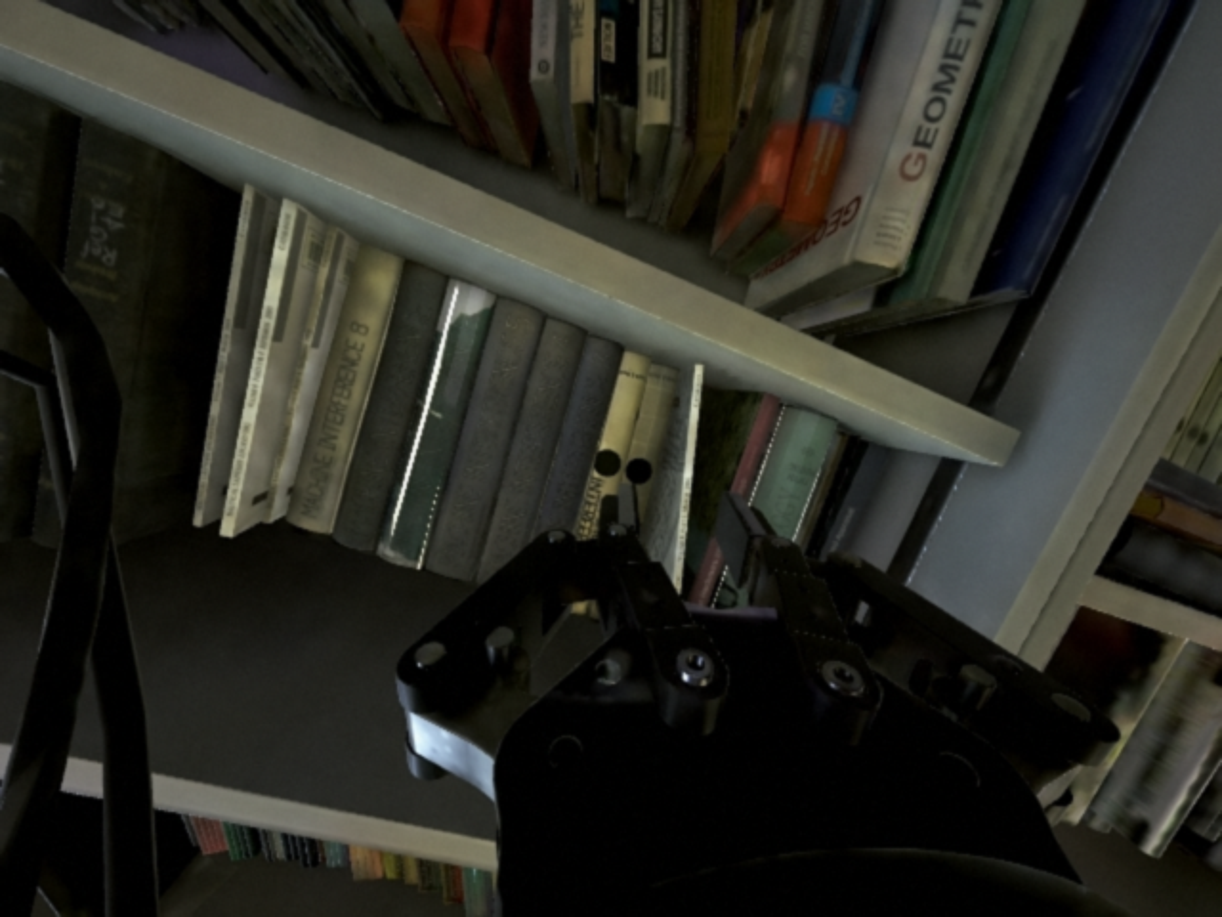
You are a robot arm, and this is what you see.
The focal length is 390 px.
**how wide would u say the dark green book at (426,470) is
In cm, please. Use a full sentence.**
To grasp the dark green book at (426,470), the gripper must open about 4.3 cm.

**So how far is the green book at (810,436) from the white journal at (306,241)? In cm, please. Use a full sentence.**
distance from the green book at (810,436) to the white journal at (306,241) is roughly 39.7 cm

**Measure the width of the cream volume at (350,371) from the image. In cm, please. Use a full sentence.**
A grasp on the cream volume at (350,371) requires a jaw opening of about 4.0 cm.

